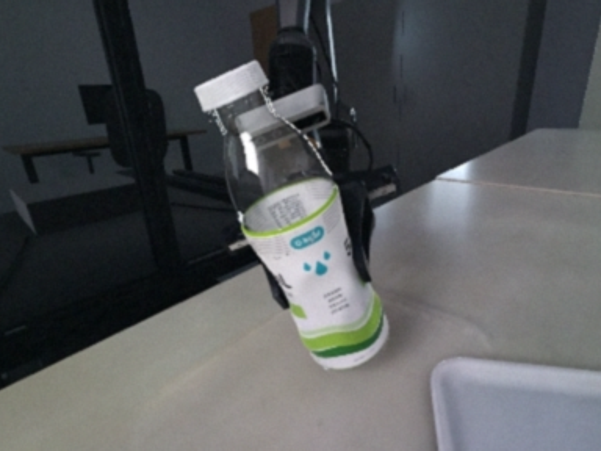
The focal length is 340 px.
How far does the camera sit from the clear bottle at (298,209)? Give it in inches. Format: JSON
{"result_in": 7.7}
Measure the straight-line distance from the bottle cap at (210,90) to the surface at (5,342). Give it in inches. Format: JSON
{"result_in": 16.7}
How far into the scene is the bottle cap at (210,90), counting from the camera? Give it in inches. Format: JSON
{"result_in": 7.0}
